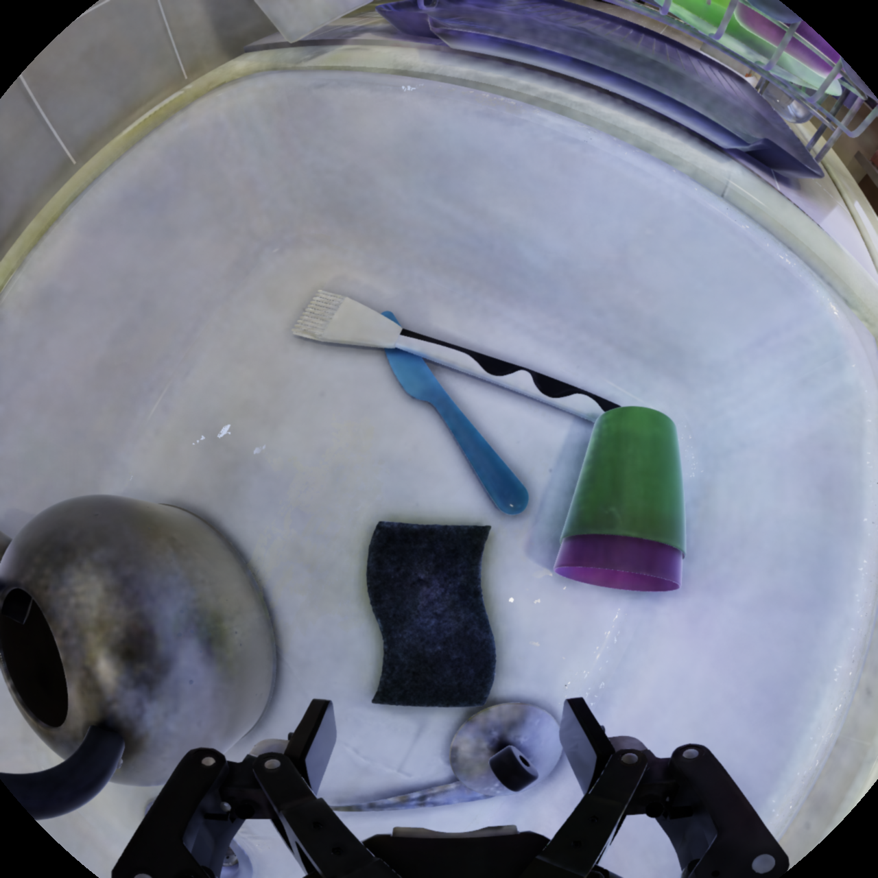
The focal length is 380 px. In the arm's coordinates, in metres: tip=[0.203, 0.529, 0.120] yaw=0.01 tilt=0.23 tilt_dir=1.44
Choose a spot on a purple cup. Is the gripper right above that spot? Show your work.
Purple cup: at (636, 565)
Spot straight below the gripper: (441, 661)
Offset right in the image ≈ 0.091 m
Offset up in the image ≈ 0.056 m
Image right, in the arm's axes = (cos(yaw), sin(yaw)) = (cos(0.01), sin(0.01)) = (1.000, 0.010)
Image up, in the arm's axes = (-sin(yaw), cos(yaw)) = (-0.010, 1.000)
Move = offset right × image right + offset up × image up = 0.091 × (1.000, 0.010) + 0.056 × (-0.010, 1.000) = (0.090, 0.057) m
Target = tip + move = (0.203, 0.529) + (0.090, 0.057) = (0.293, 0.586) m
Distance to move = √(0.090² + 0.057²) = 0.107 m
Lined up (within 0.02 m)? 0.107 ≥ 0.02, so no
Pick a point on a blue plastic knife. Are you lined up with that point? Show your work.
Blue plastic knife: at (510, 485)
Spot straight below the gripper: (441, 661)
Offset right in the image ≈ 0.043 m
Offset up in the image ≈ 0.108 m
Image right, in the arm's axes = (cos(yaw), sin(yaw)) = (cos(0.01), sin(0.01)) = (1.000, 0.010)
Image up, in the arm's axes = (-sin(yaw), cos(yaw)) = (-0.010, 1.000)
Move = offset right × image right + offset up × image up = 0.043 × (1.000, 0.010) + 0.108 × (-0.010, 1.000) = (0.042, 0.108) m
Target = tip + move = (0.203, 0.529) + (0.042, 0.108) = (0.245, 0.637) m
Distance to move = √(0.042² + 0.108²) = 0.116 m
Lined up (within 0.02 m)? 0.116 ≥ 0.02, so no
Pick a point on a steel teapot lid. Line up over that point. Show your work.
Steel teapot lid: at (527, 748)
Spot straight below the gripper: (441, 661)
Offset right in the image ≈ 0.054 m
Offset up in the image ≈ -0.067 m
Image right, in the arm's axes = (cos(yaw), sin(yaw)) = (cos(0.01), sin(0.01)) = (1.000, 0.010)
Image up, in the arm's axes = (-sin(yaw), cos(yaw)) = (-0.010, 1.000)
Move = offset right × image right + offset up × image up = 0.054 × (1.000, 0.010) + (-0.067) × (-0.010, 1.000) = (0.055, -0.066) m
Target = tip + move = (0.203, 0.529) + (0.055, -0.066) = (0.258, 0.463) m
Distance to move = √(0.055² + (-0.066)²) = 0.086 m
Lined up before moving (within 0.02 m)? 0.086 ≥ 0.02, so no
